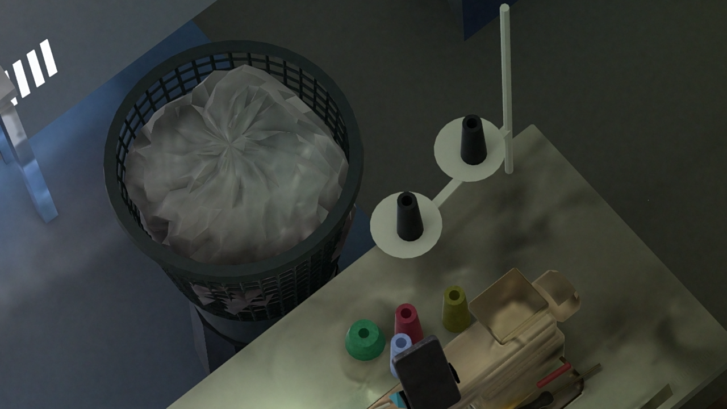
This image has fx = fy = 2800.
How far would I have to move to get from the olive green thread cone @ (x=454, y=321) to the spot at (x=546, y=346) in a straight line?
Answer: roughly 0.20m
What's the camera depth reading for the olive green thread cone @ (x=454, y=321)?
Answer: roughly 4.56m
The thread stand @ (x=455, y=163) to the dark rounded rectangular block @ (x=426, y=369), how far?
Answer: roughly 0.43m
Determine whether the laundry basket @ (x=218, y=220) is located at a distance greater than 8m from the camera. Return a boolean.
Answer: false
How far would I have to move to get from the spot at (x=296, y=222) to the screwdriver @ (x=539, y=402) in a straight line?
Answer: roughly 0.50m
Give me the depth of the thread stand @ (x=455, y=163).
Answer: roughly 4.52m
